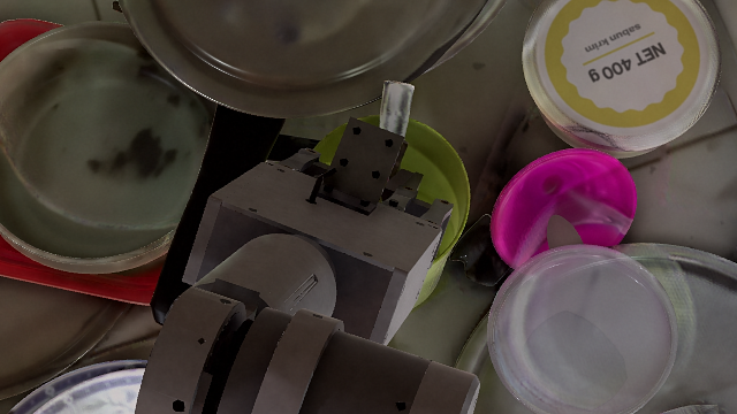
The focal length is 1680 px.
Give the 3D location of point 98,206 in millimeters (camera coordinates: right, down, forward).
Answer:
(-161, 0, 1006)

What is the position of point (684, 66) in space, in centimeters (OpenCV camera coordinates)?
(18.6, -8.3, 99.3)

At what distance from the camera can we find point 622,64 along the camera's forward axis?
0.99 meters

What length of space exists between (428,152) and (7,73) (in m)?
0.26

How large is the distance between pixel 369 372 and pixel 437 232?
0.770ft

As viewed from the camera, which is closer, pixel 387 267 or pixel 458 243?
pixel 387 267

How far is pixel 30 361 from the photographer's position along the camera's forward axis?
99.1cm

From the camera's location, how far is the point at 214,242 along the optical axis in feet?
2.32

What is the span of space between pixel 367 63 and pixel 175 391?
403 mm

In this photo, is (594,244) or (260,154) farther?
(594,244)

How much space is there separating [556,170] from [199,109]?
21.9cm

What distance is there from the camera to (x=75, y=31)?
3.289 feet

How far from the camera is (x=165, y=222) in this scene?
1.00 meters

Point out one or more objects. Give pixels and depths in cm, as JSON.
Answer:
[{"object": "clear round plastic container", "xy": [600, 332], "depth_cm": 97.9}, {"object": "small pink plastic cup", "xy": [544, 193], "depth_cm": 101.7}]

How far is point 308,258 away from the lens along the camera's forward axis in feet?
2.17

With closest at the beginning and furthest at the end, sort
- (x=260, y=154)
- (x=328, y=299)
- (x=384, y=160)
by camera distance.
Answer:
(x=328, y=299), (x=384, y=160), (x=260, y=154)

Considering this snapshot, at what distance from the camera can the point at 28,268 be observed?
38.84 inches

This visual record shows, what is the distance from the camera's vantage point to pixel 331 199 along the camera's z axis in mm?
757
